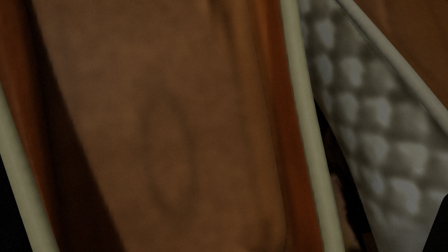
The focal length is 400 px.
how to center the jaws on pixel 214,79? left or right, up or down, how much 0.2 inches to the right, then 0.3 inches up.
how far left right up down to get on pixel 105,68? 0.8 inches to the left, then 0.5 inches up.
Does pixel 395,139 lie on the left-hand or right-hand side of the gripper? Right.
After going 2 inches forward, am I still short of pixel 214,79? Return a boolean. False
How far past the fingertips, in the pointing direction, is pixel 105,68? Approximately 1.1 inches.
